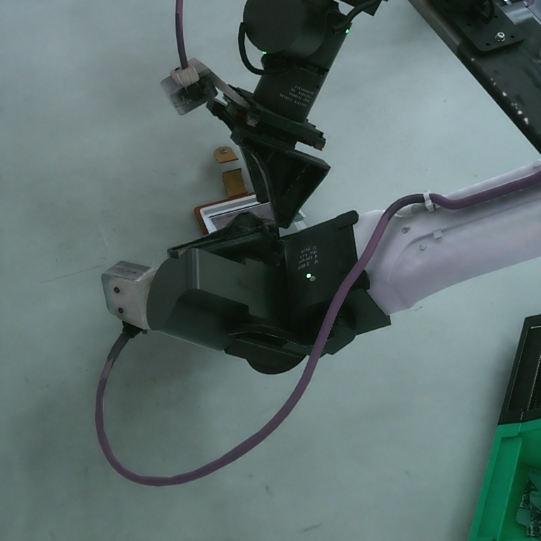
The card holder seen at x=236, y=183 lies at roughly 0.945 meters from the camera.
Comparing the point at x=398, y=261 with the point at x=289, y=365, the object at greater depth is the point at x=289, y=365.
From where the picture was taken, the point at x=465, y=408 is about 0.805 meters away.
